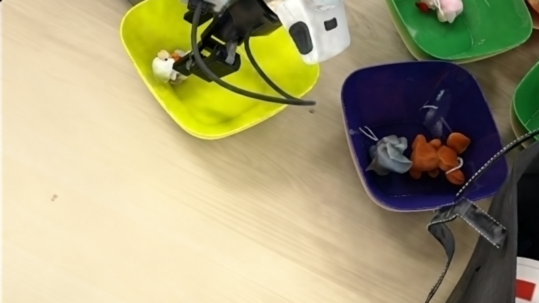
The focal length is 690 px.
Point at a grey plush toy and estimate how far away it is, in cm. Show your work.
Location: (387, 149)
Endpoints: (385, 136), (389, 172)
Size in the image = sqrt((389 - 385)**2 + (172 - 136)**2) = 36 px
True size ~ 4.8 cm
Distance from the camera = focal length * true size / size in the image = 690 * 4.8 / 36 = 92.0 cm
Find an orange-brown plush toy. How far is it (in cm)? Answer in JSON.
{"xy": [435, 152], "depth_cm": 87.8}
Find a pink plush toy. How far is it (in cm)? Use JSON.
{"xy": [439, 0], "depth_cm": 99.4}
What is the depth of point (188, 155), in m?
0.833
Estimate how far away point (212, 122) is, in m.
0.854
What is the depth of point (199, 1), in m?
0.627
